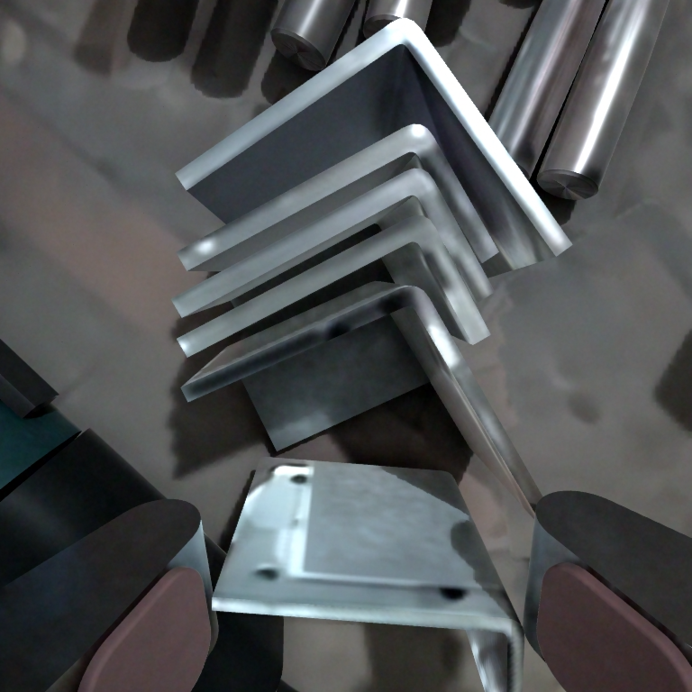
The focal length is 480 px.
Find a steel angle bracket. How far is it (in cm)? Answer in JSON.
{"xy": [323, 544], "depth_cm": 13.0}
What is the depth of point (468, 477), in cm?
19.4
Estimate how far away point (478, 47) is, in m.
0.187
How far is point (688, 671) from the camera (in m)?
0.075
